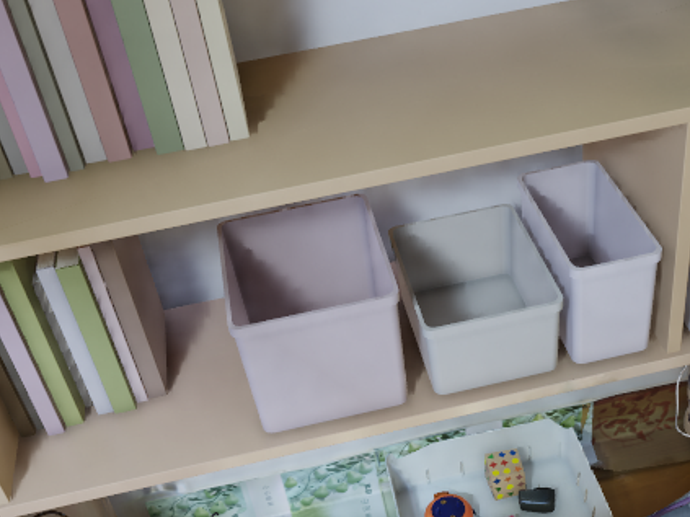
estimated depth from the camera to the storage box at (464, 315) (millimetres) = 1289
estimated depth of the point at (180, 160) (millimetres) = 1036
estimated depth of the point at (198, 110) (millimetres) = 1028
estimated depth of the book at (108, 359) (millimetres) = 1186
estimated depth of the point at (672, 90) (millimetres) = 1014
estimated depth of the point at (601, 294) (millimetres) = 1121
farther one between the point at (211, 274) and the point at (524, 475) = point at (524, 475)
